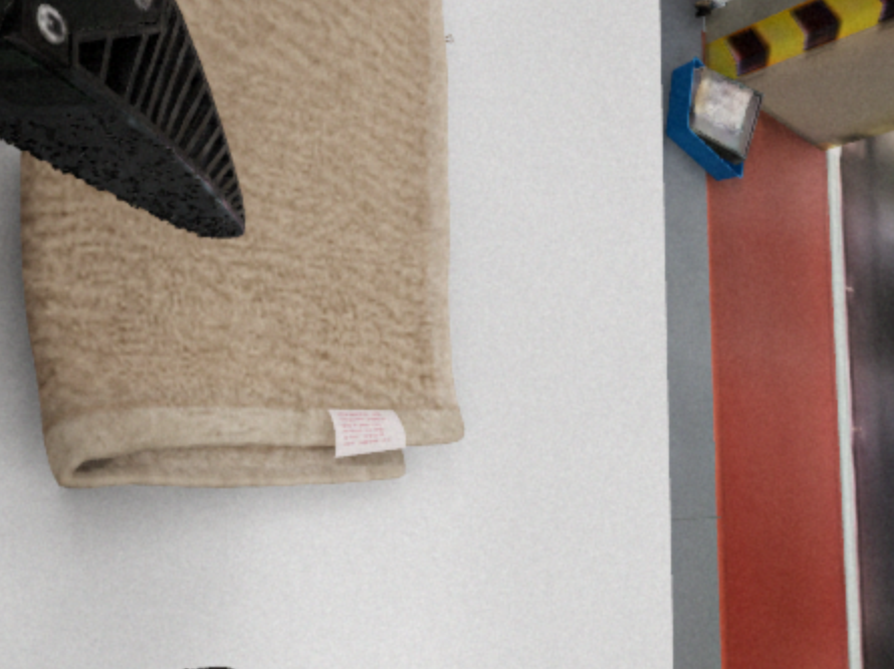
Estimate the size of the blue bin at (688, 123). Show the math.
True span ≈ 23.0 cm
Edge pixels: (696, 162), (720, 74)
Apparent span = sqrt((720 - 696)^2 + (162 - 74)^2) = 91 px
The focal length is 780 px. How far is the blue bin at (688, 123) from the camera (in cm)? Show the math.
Depth = focal length * true span / apparent span = 780 * 23.0 / 91 = 197.1 cm
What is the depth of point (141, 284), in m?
0.250
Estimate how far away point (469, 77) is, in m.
0.374
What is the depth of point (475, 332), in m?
0.366
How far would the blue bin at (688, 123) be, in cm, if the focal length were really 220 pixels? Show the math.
Depth = focal length * true span / apparent span = 220 * 23.0 / 91 = 55.6 cm
